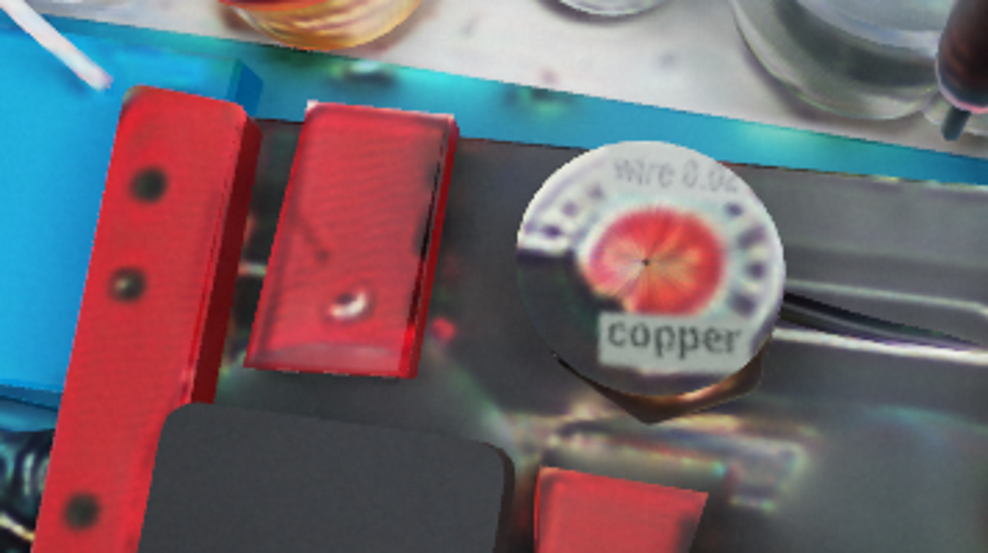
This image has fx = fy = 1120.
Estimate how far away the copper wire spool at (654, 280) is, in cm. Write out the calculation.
Actual size ~ 3.2 cm
Opposite edges: (608, 144), (698, 411)
Size in pixels = sqrt((698 - 608)**2 + (411 - 144)**2) = 282 px
Distance = focal length * actual size / size in pixels = 1120 * 3.2 / 282 = 12.7 cm
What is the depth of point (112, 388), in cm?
13.5
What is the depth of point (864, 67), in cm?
14.2
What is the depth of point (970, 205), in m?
0.14
